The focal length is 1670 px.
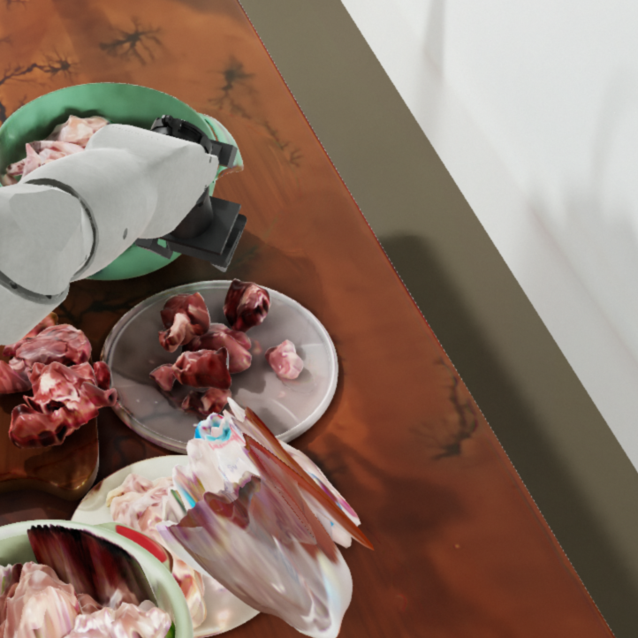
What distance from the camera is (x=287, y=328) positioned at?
2.03m

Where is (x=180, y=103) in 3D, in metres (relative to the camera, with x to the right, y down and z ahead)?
(-0.176, -0.274, 2.125)

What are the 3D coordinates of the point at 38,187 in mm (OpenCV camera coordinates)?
(-231, -108, 1369)

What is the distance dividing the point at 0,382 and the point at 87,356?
0.10m

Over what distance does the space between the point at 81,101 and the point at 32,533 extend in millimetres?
692

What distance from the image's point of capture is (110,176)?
1479 mm

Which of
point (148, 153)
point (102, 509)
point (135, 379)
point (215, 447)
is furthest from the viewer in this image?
point (135, 379)

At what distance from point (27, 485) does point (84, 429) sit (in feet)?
0.30

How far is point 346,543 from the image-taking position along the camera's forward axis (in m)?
1.79

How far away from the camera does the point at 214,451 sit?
168.2 cm

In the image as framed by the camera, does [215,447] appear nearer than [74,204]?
No

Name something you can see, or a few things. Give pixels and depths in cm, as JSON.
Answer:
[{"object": "raw meat", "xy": [55, 607], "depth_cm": 159.6}]

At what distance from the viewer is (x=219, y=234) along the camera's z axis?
183.1 centimetres

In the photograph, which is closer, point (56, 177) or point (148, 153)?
point (56, 177)

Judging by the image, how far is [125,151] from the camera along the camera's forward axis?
1.57m

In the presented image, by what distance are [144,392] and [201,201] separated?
28.3 cm

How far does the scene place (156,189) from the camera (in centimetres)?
157.4

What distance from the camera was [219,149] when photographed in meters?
1.86
